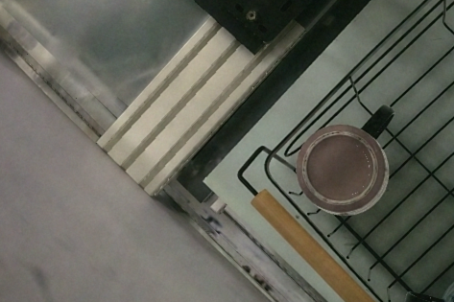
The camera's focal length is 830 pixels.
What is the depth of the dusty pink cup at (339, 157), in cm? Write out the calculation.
Physical span ≈ 8.3 cm
Edges: (298, 153), (387, 162)
Apparent span = √((387 - 298)² + (162 - 153)²) = 89 px
Depth = focal length × physical span / apparent span = 830 × 8.3 / 89 = 77.4 cm
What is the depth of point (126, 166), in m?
0.956
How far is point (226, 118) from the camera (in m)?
0.945
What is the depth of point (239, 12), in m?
0.911
